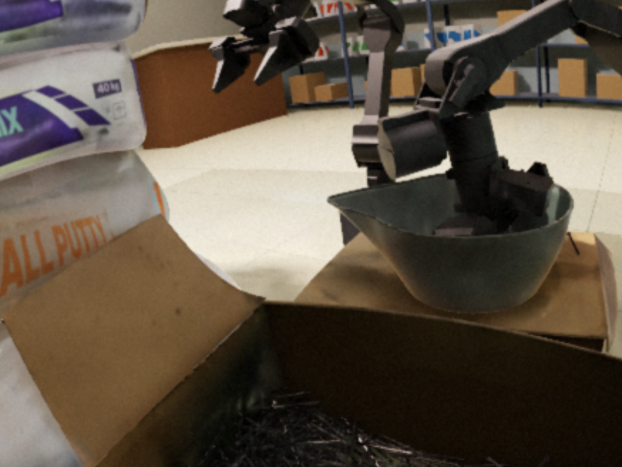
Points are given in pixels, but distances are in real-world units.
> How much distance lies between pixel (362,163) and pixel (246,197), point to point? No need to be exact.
40 in
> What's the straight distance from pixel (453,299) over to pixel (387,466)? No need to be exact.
8 in
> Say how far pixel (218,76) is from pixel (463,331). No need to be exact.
19 in
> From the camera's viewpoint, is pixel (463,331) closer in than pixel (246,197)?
Yep
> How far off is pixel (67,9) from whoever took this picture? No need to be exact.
13 in
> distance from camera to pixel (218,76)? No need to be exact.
25 in
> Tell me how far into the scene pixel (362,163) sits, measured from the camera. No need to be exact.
37 in
